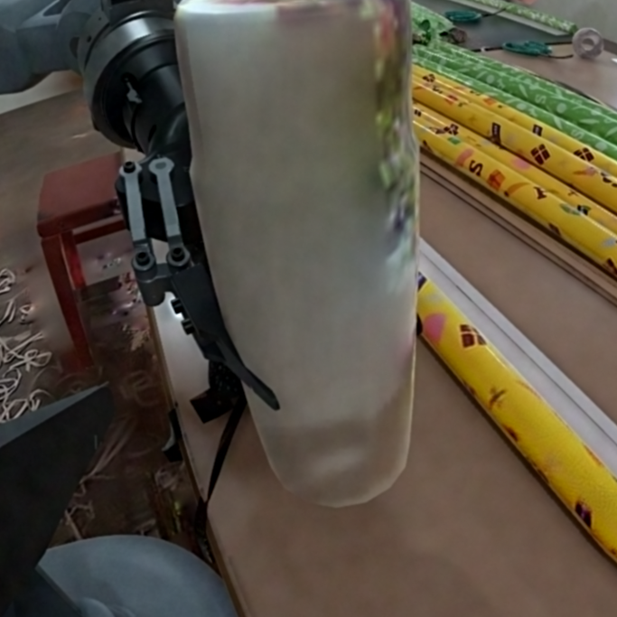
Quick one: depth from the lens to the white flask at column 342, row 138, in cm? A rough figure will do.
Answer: 12 cm
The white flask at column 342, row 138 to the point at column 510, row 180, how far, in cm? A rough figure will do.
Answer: 40 cm
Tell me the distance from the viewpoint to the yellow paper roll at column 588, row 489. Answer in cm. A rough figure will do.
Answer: 24 cm
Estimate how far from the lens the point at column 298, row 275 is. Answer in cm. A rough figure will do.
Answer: 14 cm
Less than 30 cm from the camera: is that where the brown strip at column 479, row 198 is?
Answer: no
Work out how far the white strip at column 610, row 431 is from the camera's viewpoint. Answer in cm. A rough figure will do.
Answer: 29 cm
